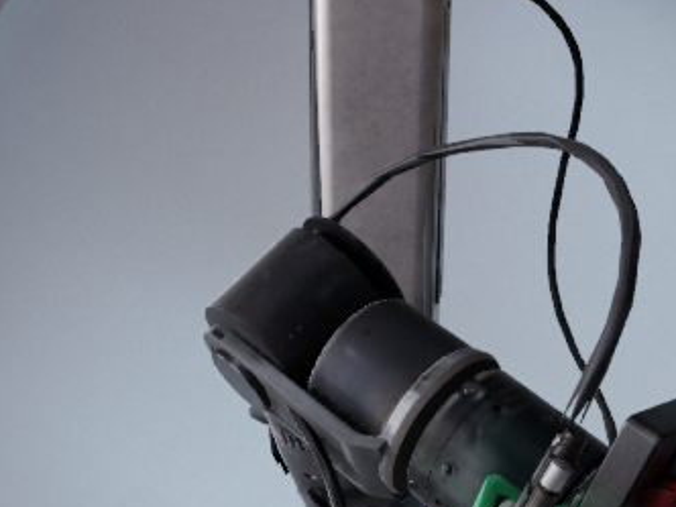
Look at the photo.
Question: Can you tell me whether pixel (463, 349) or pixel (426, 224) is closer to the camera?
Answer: pixel (463, 349)

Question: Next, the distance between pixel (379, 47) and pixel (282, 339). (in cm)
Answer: 26.5

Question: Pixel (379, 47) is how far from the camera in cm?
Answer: 59.4

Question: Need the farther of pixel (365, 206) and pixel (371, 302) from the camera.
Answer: pixel (365, 206)

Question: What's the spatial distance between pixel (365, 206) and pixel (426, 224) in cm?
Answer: 3.9

